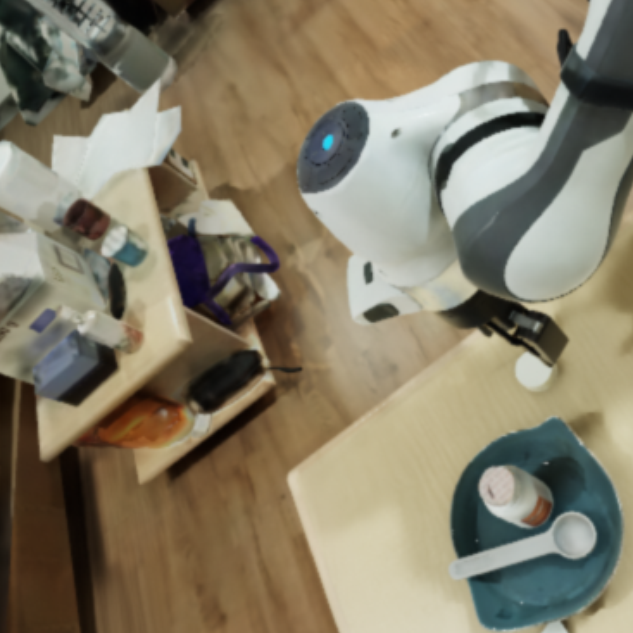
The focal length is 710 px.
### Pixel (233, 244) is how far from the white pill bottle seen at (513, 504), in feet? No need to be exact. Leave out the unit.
5

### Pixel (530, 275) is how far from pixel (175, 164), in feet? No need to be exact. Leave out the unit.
7

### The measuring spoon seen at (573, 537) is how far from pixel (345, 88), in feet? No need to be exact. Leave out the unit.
7

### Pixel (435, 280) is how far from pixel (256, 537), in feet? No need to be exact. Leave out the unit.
5

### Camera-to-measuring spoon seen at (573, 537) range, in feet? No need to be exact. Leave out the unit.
2

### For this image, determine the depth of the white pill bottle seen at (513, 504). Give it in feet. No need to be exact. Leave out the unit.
2

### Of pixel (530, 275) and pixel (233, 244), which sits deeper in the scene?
pixel (233, 244)

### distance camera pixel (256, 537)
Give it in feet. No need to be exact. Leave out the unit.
6

